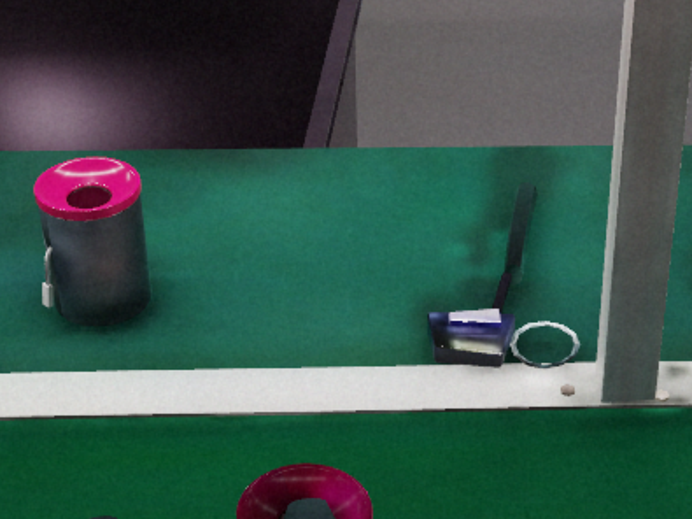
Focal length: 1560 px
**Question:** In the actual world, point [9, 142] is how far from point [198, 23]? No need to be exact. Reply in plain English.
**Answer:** 0.3 meters

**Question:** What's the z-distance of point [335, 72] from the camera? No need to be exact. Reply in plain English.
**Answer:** 1.8 meters, roughly.

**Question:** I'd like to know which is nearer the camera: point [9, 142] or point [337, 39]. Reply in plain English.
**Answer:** Point [337, 39] is closest.

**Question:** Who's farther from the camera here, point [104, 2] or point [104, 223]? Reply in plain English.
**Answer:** That's point [104, 2].

